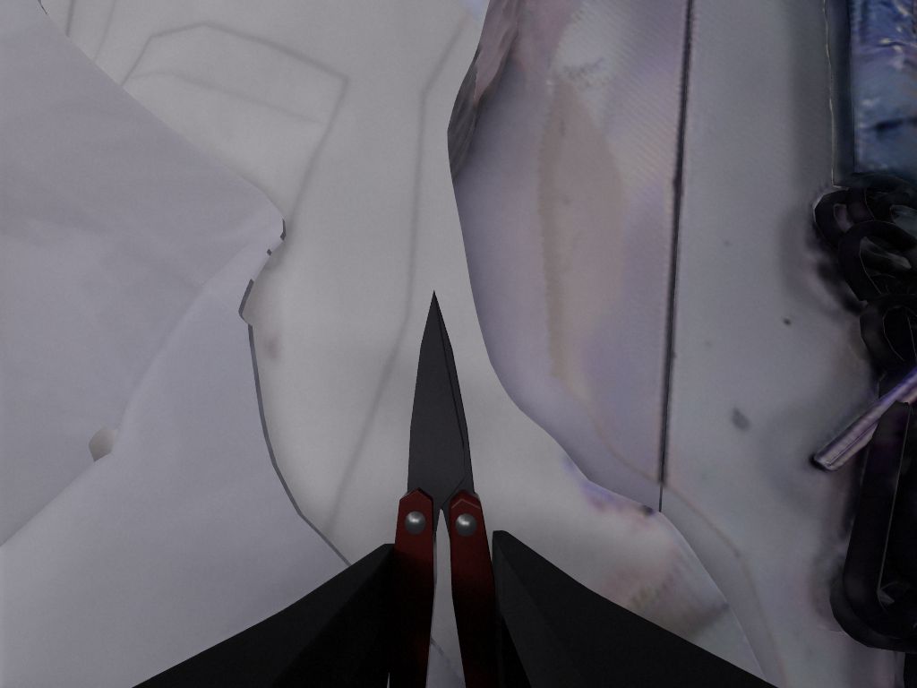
1. The distance from the gripper fingertips to the spot at pixel (45, 618) is what (cm)?
13.7 cm
2. Does the spot at pixel (193, 59) lie on the left-hand or right-hand side of the gripper?
Left
3. Which way should you move, and how far in each direction, so you point directly at the spot at pixel (861, 318) (cm)?
Right: 29.4 cm, up: 5.5 cm
